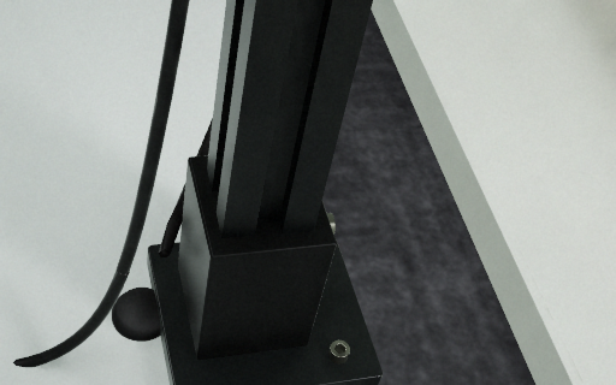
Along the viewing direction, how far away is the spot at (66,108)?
I'd estimate 422 mm.
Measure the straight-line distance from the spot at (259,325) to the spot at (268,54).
About 117 mm, straight-line.
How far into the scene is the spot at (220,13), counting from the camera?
About 484 mm.
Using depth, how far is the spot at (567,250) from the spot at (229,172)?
About 173 mm apart.
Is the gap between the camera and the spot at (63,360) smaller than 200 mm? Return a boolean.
False
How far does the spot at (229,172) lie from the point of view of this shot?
About 279 mm from the camera.
